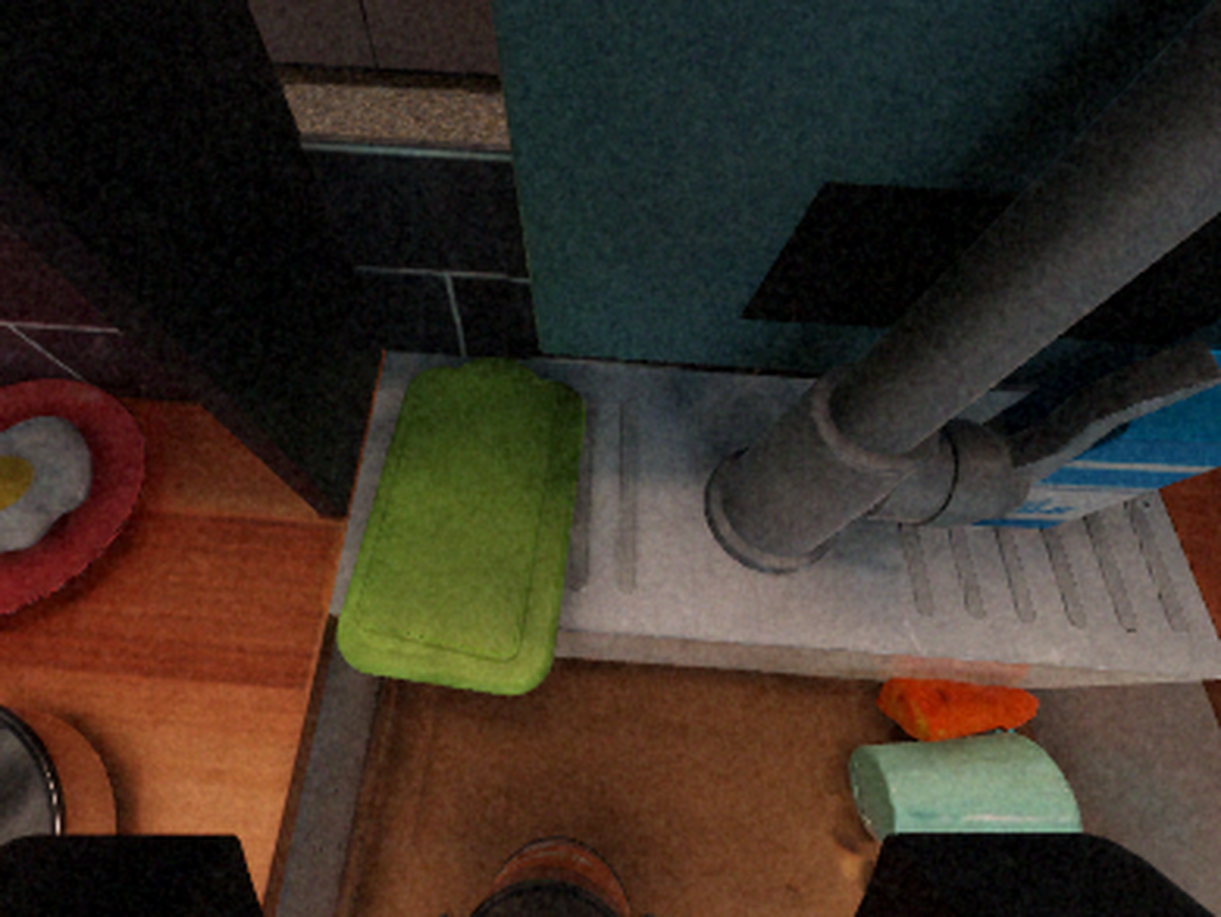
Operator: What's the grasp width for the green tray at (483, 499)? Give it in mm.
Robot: 73 mm
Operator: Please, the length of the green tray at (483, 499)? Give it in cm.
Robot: 12.7 cm.
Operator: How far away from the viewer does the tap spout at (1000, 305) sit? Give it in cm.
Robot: Maybe 9.6 cm.
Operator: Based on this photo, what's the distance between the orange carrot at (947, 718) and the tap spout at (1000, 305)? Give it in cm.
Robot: ~21.0 cm
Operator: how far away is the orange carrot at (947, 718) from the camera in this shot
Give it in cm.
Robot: Maybe 23.1 cm.
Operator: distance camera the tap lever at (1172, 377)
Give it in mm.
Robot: I'd estimate 119 mm.
